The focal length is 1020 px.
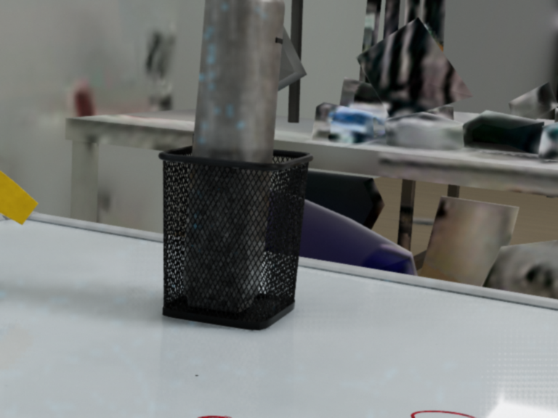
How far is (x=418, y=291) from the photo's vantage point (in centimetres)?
76.7

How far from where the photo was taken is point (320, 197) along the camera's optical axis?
236.3 cm

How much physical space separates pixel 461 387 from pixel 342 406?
0.077 m

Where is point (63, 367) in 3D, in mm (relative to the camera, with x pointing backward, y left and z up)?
(-549, 116, -85)

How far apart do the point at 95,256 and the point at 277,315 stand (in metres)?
0.219

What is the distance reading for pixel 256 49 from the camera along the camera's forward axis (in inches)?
24.81

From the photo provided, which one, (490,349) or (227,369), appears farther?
(490,349)

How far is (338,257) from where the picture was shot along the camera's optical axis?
2.099 meters

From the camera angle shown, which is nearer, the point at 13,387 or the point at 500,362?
the point at 13,387

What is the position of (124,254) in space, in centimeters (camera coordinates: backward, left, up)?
(-83.4, 12.6, -3.7)

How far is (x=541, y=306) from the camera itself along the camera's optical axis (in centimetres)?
73.8

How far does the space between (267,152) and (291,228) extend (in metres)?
0.054

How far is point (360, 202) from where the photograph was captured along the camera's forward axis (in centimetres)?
233.0

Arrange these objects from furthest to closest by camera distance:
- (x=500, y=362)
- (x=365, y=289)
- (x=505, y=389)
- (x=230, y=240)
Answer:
(x=365, y=289) → (x=230, y=240) → (x=500, y=362) → (x=505, y=389)

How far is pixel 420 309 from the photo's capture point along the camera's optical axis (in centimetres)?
71.4

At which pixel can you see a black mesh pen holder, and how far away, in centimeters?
(273, 307), 65.2 centimeters

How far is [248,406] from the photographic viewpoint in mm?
508

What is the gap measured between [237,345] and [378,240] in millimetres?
1625
